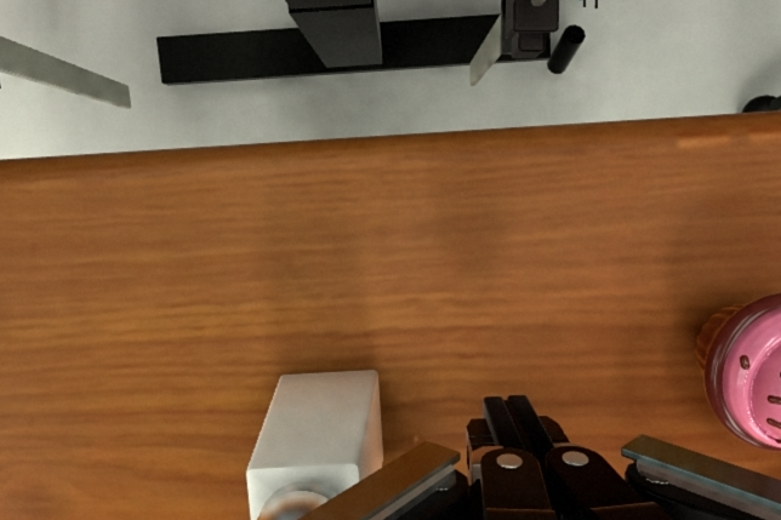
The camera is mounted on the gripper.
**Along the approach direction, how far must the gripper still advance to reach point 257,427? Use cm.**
Approximately 4.0 cm.

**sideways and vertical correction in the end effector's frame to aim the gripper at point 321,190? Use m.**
Go 0.058 m left and 0.069 m up.

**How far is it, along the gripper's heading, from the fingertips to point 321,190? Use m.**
Around 0.040 m forward.

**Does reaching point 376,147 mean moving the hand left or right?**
left

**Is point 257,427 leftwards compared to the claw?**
yes

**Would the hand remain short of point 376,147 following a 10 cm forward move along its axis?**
no

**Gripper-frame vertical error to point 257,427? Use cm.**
The gripper should go 1.7 cm down.

